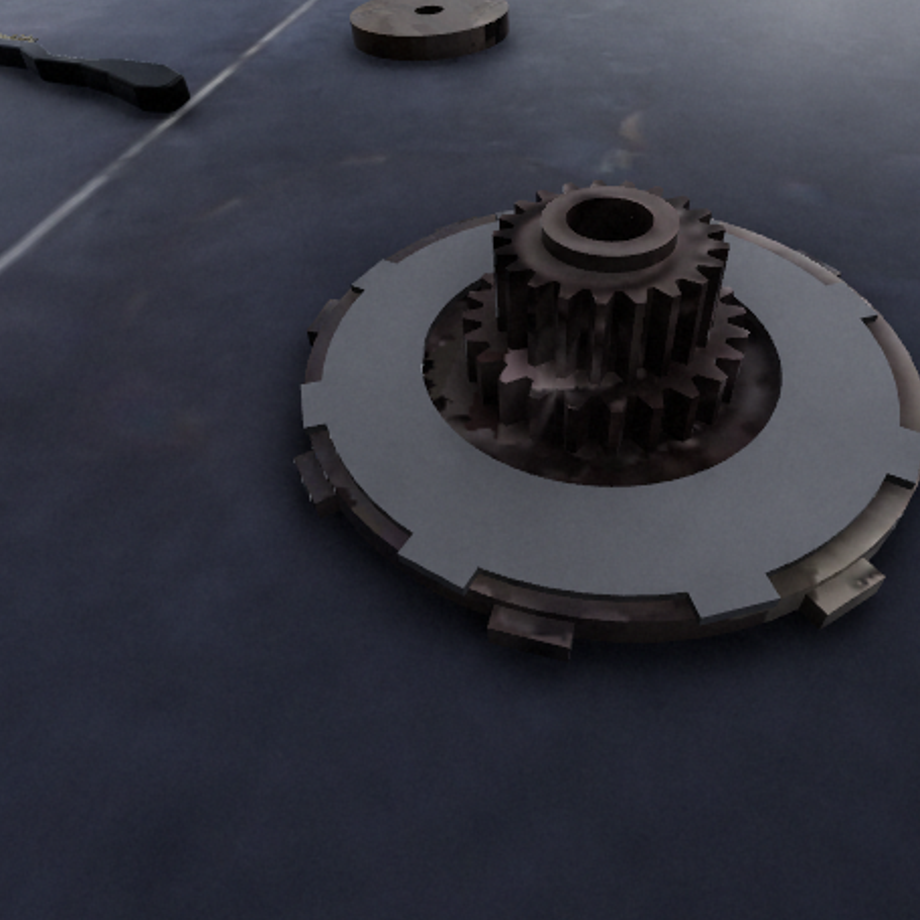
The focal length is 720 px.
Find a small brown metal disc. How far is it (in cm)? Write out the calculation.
Position in the image: (391, 35)
Edge pixels: (351, 24), (509, 24)
Size in pixels = 509 - 351 = 158 px
Actual size ≈ 6.1 cm
Depth = focal length × actual size / size in pixels = 720 × 6.1 / 158 = 27.8 cm
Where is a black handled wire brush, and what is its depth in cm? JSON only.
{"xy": [136, 81], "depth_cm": 24.5}
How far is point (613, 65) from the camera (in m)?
0.259
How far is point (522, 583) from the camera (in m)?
0.097
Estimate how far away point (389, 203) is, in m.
0.192
